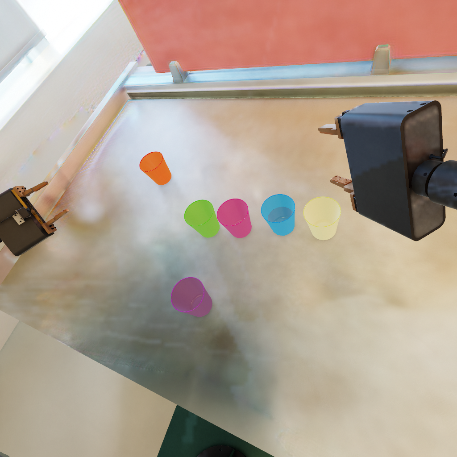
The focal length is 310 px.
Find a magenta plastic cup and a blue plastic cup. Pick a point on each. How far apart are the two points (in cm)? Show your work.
Magenta plastic cup: pixel (237, 217), depth ≈ 82.0 cm
Blue plastic cup: pixel (281, 211), depth ≈ 75.6 cm
Offset across the image ≈ 10.6 cm
Depth offset = 82.0 - 75.6 = 6.4 cm
Distance = sqrt(offset across the image^2 + depth offset^2) = sqrt(10.6^2 + 6.4^2) = 12.4 cm
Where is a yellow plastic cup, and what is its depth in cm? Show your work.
Location: (317, 210)
Edge pixels: (315, 197), (333, 235)
Size in pixels = sqrt((333 - 315)^2 + (235 - 197)^2) = 42 px
Actual size ≈ 9.8 cm
Depth = focal length * actual size / size in pixels = 310 * 9.8 / 42 = 72.3 cm
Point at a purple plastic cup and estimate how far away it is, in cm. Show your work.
Location: (187, 301)
Edge pixels: (172, 289), (211, 302)
Size in pixels = sqrt((211 - 172)^2 + (302 - 289)^2) = 41 px
Actual size ≈ 9.7 cm
Depth = focal length * actual size / size in pixels = 310 * 9.7 / 41 = 73.3 cm
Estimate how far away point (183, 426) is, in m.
1.08
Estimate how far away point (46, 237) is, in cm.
76.3
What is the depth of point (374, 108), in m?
0.33
